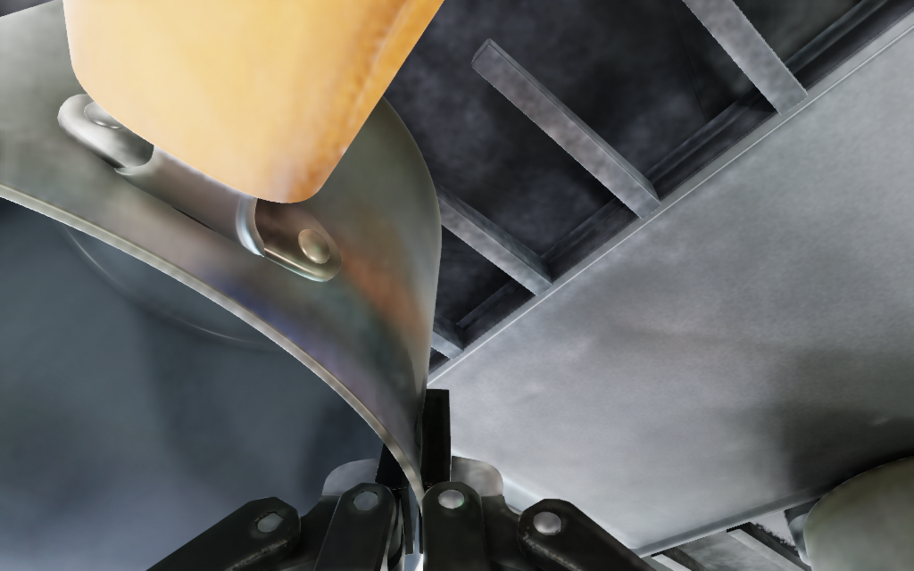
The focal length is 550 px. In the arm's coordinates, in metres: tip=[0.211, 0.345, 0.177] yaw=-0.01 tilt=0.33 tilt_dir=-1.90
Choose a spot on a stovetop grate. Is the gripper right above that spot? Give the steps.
Stovetop grate: pixel (496, 244)
Going straight down, the gripper lands at: (458, 226)
Gap right in the picture ≈ 0.016 m
Gap up in the picture ≈ -0.008 m
Picture right, in the arm's axes = (cos(yaw), sin(yaw)) = (cos(-0.01), sin(-0.01)) = (1.000, -0.010)
Picture up, in the arm's axes = (-sin(yaw), cos(yaw)) = (0.010, 1.000)
Move = gap right × picture right + gap up × picture up = 0.016 × (1.000, -0.010) + (-0.008) × (0.010, 1.000) = (0.016, -0.008) m
Target = tip + move = (0.211, 0.345) + (0.016, -0.008) = (0.227, 0.337) m
Distance to move = √(0.016² + (-0.008)²) = 0.018 m
Lined up (within 0.02 m)? 0.018 < 0.02, so yes
